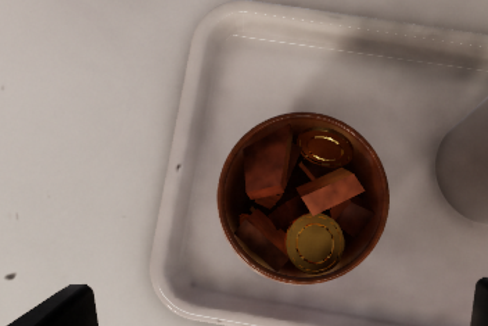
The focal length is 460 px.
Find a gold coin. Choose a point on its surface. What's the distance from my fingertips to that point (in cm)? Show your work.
Where the fingertips would meet: at (285, 312), depth ≈ 12.2 cm
Gold coin: at (307, 240), depth ≈ 18.9 cm
Forward = object depth − fingertip depth = 18.9 − 12.2 = 6.7 cm
Right of the fingertips ≈ 1.1 cm
Down from the fingertips ≈ -0.7 cm
Straight-line distance = √(forward² + right² + down²) = √(6.7² + 1.1² + (-0.7)²) = 6.8 cm
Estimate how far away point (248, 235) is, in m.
0.19
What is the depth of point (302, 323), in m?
0.23
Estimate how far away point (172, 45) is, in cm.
27.1
